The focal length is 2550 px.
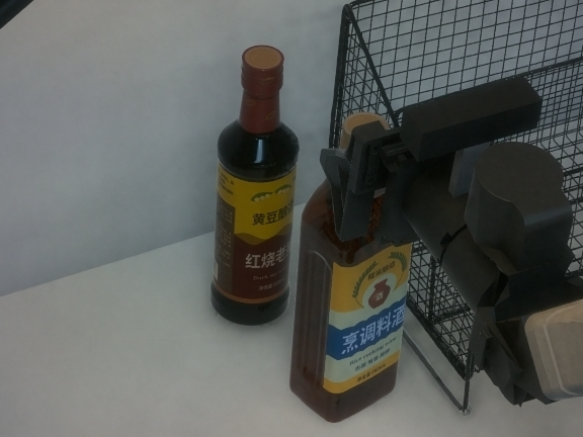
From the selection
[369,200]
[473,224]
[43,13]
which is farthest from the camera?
[43,13]

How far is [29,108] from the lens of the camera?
1933 millimetres

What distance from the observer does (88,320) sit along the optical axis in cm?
202.1

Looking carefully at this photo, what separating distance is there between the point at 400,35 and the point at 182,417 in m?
0.372

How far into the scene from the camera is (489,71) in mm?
2068

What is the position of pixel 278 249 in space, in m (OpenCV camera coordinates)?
(-0.010, 0.024, 1.979)

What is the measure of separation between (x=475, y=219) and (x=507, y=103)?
8.3cm

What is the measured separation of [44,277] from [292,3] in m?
0.298

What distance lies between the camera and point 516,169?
162.2 centimetres

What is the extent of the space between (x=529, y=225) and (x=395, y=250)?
280mm

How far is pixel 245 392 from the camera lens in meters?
1.968

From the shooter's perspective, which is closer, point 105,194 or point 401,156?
point 401,156

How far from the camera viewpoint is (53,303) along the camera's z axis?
80.06 inches

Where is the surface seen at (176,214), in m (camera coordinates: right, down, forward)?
(-0.094, -0.003, 2.080)

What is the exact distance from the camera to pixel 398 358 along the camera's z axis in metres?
1.951

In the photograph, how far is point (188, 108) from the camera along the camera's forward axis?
2014mm

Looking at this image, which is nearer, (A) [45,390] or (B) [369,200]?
(B) [369,200]
